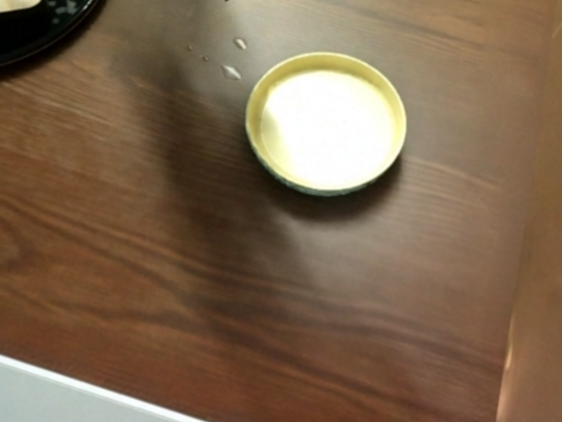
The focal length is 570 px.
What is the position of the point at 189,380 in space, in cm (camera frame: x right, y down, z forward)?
(-9.3, 17.2, 57.9)

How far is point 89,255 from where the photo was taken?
2.050 ft

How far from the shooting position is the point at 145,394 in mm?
573

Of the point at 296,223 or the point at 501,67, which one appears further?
the point at 501,67

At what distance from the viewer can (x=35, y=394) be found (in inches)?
8.47

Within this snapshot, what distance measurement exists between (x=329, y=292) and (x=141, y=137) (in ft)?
0.95

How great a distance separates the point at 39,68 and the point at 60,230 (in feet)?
0.73

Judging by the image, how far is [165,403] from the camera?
0.57 meters

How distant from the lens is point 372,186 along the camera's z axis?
0.66m

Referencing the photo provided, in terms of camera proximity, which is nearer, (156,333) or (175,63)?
(156,333)

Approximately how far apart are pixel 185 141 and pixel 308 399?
326 millimetres

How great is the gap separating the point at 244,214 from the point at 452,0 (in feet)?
1.38

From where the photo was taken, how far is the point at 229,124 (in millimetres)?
689

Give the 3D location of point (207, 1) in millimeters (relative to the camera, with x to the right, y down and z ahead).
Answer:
(-99, -281, 757)

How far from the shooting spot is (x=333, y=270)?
62.5 centimetres

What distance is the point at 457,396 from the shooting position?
57.8cm

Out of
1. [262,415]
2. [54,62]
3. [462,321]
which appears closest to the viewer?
[262,415]
